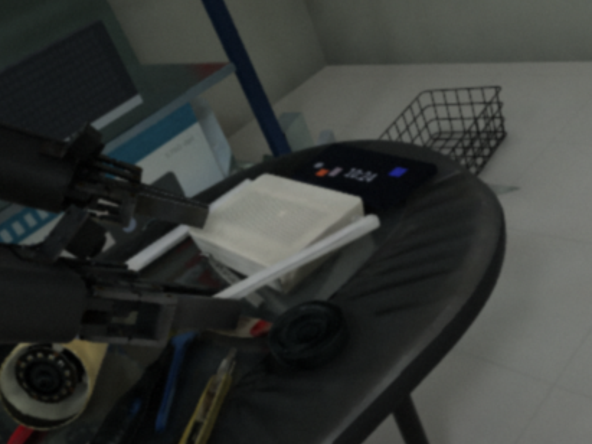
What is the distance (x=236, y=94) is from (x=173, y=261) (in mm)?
1427

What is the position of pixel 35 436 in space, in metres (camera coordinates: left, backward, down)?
(0.203, -0.513, 0.167)

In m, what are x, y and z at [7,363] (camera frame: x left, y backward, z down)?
(0.219, -0.500, 0.108)

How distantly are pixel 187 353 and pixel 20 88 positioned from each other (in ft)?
2.773

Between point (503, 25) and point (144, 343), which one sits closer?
point (144, 343)

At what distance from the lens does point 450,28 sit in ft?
5.937

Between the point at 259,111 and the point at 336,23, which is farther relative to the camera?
the point at 336,23

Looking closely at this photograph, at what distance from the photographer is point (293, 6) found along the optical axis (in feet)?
6.923

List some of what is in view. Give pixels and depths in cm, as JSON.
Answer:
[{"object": "white router", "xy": [252, 219], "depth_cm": 60.3}, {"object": "black screwdriver", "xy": [118, 437], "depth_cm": 45.0}, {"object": "yellow utility knife", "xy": [213, 400], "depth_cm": 45.6}]

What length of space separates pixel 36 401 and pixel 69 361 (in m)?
0.043

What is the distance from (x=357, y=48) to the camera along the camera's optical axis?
210.1cm

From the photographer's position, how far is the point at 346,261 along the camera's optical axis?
554 millimetres

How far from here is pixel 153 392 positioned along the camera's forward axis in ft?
1.654

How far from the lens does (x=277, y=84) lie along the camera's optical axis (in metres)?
2.118

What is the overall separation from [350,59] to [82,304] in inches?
74.95

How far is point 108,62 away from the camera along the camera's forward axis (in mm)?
1280

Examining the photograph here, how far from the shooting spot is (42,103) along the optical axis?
1212 millimetres

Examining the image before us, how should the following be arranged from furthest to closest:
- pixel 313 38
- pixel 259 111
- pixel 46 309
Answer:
1. pixel 313 38
2. pixel 259 111
3. pixel 46 309
